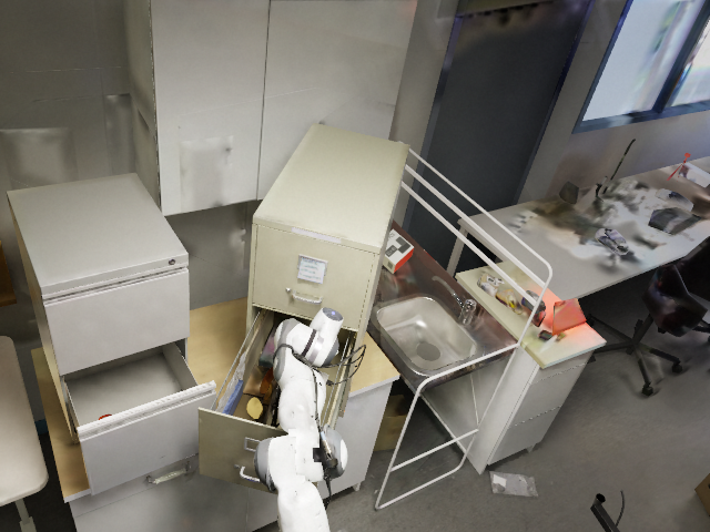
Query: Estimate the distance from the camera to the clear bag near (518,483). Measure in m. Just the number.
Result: 3.07
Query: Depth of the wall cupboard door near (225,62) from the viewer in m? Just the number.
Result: 1.91
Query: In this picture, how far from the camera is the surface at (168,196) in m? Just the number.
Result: 2.09
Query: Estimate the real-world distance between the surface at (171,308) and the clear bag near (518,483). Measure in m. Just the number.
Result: 2.20
